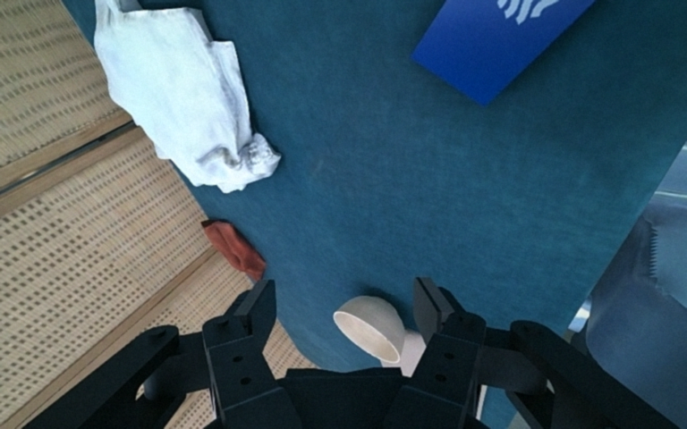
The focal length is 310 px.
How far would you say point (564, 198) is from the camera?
0.700 ft

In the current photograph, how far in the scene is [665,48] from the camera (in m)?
0.141

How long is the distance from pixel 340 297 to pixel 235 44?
438 mm

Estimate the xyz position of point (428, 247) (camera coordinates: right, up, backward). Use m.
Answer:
(0.092, -0.035, -0.332)

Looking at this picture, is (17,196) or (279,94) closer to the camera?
(279,94)

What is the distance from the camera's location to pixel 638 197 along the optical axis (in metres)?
0.187

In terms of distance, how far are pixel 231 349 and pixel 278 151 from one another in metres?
0.320

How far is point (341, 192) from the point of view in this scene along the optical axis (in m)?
0.359

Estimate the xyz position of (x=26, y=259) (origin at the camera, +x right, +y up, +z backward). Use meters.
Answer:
(-0.725, -0.103, -0.708)

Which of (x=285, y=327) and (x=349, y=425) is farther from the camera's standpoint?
(x=285, y=327)

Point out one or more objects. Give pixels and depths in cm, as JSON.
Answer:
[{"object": "reddish-brown cloth", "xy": [241, 252], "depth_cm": 66.7}, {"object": "white cloth", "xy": [188, 115], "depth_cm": 35.5}, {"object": "cream bowl", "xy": [364, 316], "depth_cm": 43.0}]

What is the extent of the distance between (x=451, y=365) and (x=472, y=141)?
0.613 feet

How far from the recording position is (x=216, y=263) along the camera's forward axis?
1.140m

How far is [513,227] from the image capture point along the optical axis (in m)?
0.253

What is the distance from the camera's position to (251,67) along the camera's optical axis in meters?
0.306

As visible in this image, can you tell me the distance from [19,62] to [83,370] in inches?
31.29

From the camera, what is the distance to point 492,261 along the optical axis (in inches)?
11.50

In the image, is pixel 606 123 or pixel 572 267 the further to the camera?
pixel 572 267
